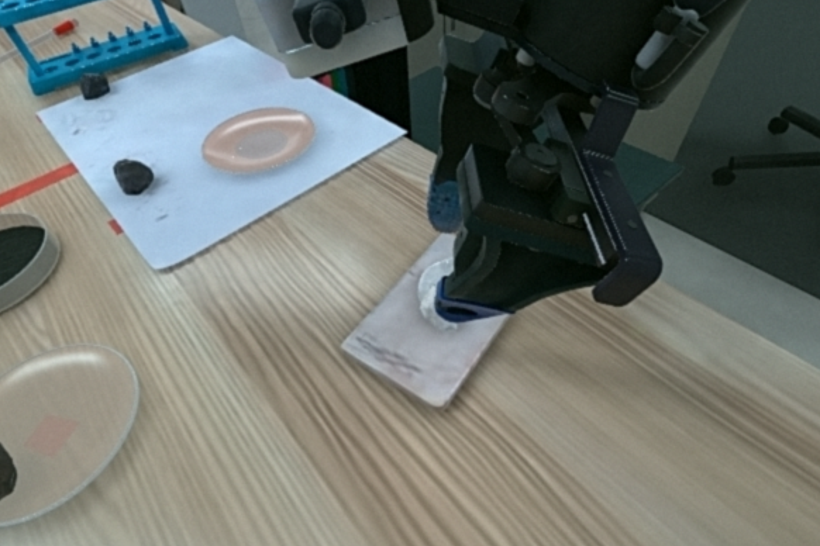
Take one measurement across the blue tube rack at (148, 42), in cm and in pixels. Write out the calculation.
Actual size: about 14.5 cm
Edges: (17, 48), (161, 1)
Apparent size = sqrt((161 - 17)^2 + (48 - 1)^2) = 151 px
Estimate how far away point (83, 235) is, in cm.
31.8
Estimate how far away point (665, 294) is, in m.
0.240
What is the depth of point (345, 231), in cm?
29.4
